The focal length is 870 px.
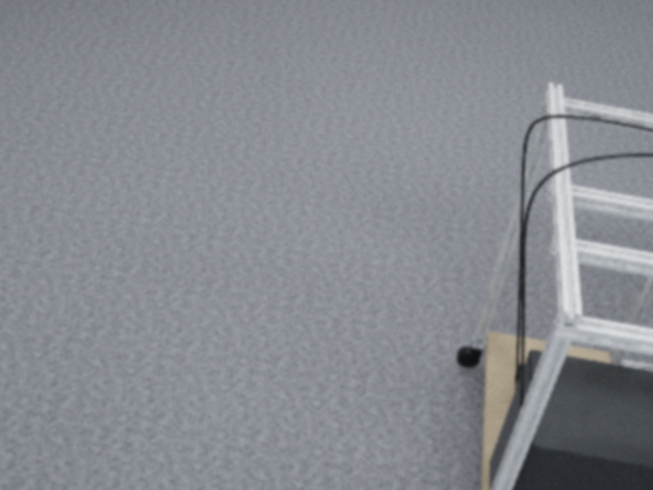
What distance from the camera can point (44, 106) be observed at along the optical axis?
6.829 ft

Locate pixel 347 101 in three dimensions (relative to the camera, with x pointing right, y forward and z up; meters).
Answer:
(0.054, 2.230, 0.366)

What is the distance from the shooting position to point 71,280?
5.511ft

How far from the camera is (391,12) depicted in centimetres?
262.5

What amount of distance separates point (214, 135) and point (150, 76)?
0.955ft

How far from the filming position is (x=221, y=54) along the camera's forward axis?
233.7 centimetres

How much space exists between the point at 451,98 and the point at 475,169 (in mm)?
309

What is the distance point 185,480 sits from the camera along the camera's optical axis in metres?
1.386

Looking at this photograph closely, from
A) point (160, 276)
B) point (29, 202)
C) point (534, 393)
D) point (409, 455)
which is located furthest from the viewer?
point (29, 202)

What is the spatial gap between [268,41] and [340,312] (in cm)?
102.8

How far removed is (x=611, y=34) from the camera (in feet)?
8.791

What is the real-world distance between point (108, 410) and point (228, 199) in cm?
57.7

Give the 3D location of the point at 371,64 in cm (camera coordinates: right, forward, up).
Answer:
(12.2, 238.1, 49.4)

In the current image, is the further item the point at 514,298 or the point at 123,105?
the point at 123,105

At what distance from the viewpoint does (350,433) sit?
1.475 metres

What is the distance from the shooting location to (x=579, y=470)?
1.075 m

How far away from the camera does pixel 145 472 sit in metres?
1.392

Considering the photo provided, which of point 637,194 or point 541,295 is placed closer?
point 541,295

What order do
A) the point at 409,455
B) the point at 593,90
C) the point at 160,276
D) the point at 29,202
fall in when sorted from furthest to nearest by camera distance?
1. the point at 593,90
2. the point at 29,202
3. the point at 160,276
4. the point at 409,455

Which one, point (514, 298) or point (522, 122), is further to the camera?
point (522, 122)

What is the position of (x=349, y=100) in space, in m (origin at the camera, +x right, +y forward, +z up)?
(0.059, 2.236, 0.372)

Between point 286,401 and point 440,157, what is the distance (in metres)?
0.821

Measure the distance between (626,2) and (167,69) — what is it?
1597mm
